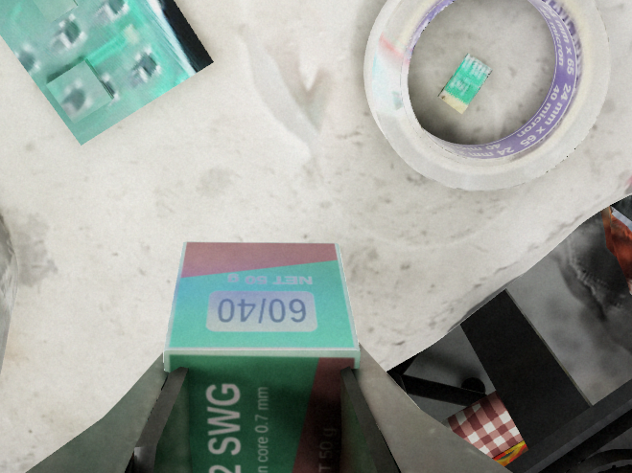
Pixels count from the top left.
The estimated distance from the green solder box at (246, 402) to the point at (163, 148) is 247 mm.
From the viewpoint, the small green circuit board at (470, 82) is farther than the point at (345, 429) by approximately 233 mm.
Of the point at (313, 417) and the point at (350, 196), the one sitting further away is the point at (350, 196).
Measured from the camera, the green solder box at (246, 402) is 129 mm away.
